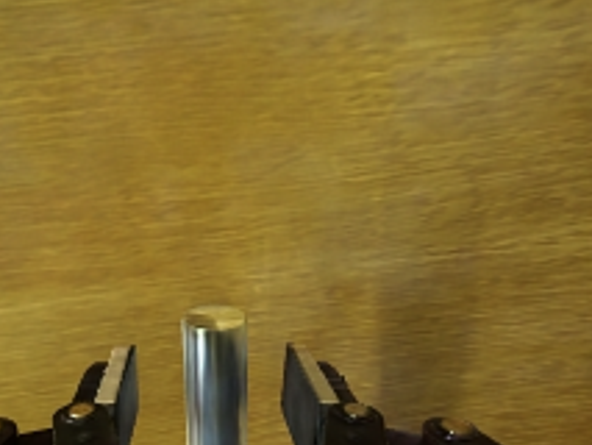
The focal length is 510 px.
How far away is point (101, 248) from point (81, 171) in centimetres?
2.8

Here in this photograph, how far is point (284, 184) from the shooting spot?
0.188 m

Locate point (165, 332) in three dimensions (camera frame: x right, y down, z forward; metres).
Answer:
(-0.052, 0.042, 0.185)

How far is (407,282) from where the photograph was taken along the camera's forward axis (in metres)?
0.214

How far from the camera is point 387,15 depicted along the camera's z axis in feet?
0.612

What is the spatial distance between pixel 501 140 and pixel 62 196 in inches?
6.37

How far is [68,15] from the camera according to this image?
5.99 inches

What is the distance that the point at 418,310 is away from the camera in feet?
0.716

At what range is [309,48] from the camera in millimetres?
180

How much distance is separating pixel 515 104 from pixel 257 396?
147 millimetres

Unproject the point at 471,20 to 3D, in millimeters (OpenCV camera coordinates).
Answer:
(55, -68, 197)

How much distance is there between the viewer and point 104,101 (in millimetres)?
161

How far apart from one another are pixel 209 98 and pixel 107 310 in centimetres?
8.4

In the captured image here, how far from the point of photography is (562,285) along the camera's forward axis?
9.34 inches

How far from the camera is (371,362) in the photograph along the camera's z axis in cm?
21.7

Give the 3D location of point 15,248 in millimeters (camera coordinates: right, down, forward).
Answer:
(-99, 9, 160)
